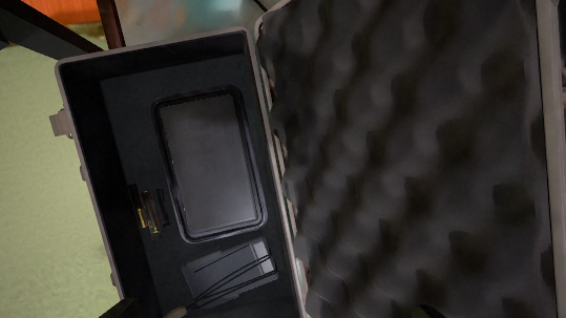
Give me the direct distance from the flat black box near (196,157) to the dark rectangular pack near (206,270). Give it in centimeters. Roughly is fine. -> 11
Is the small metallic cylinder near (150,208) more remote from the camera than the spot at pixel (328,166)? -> yes
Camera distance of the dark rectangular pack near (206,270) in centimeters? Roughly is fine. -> 25
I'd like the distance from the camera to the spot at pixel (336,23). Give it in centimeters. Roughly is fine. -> 14
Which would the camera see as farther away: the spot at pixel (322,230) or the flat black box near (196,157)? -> flat black box near (196,157)
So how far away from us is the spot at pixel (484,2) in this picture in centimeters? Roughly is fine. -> 10
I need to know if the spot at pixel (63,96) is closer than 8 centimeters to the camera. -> no
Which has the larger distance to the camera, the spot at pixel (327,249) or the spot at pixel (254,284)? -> spot at pixel (254,284)
